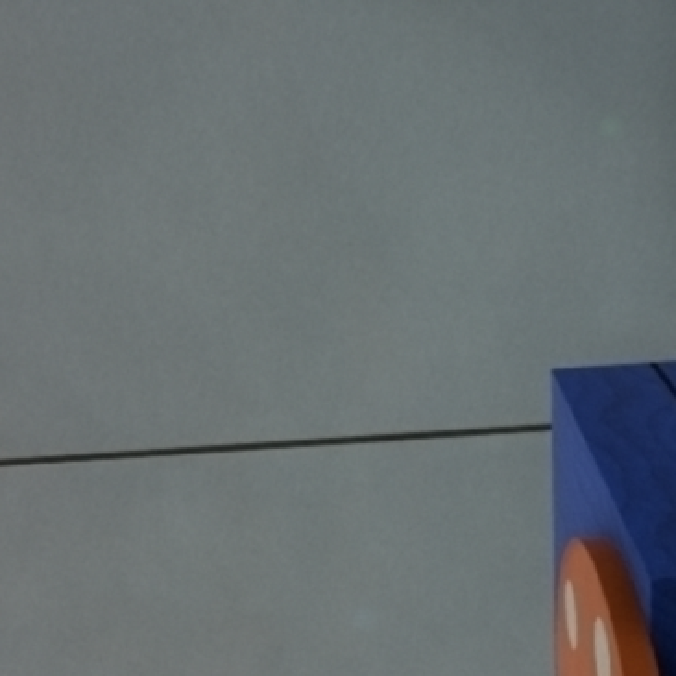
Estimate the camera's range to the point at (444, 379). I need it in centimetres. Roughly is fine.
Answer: Its depth is about 50 centimetres.
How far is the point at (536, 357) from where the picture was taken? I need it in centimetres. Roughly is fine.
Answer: Roughly 50 centimetres.
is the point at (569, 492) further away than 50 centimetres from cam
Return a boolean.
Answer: False
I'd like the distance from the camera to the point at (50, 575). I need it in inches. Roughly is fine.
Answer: I'd estimate 21 inches.
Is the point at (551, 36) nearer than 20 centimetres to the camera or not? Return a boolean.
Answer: False
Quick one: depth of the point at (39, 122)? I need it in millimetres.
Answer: Somewhere near 486 millimetres.
